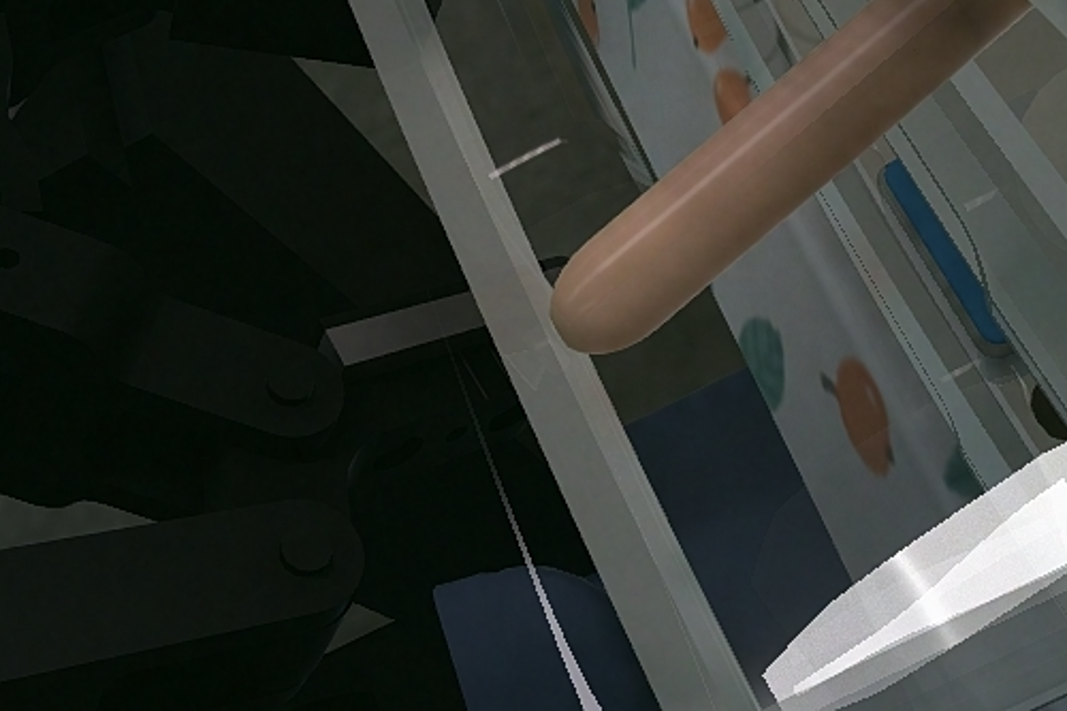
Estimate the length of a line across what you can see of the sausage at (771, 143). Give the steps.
Physical size: about 1.2 cm
Opposite edges: (742, 109), (815, 193)
Apparent size = sqrt((815 - 742)^2 + (193 - 109)^2) = 111 px
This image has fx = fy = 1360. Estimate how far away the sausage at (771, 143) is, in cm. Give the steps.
Depth = focal length * physical size / apparent size = 1360 * 1.2 / 111 = 14.7 cm
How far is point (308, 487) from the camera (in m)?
0.14
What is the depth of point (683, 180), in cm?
14.2
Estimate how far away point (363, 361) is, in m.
0.15
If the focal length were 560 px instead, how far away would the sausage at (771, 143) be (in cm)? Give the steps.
Depth = focal length * physical size / apparent size = 560 * 1.2 / 111 = 6.1 cm
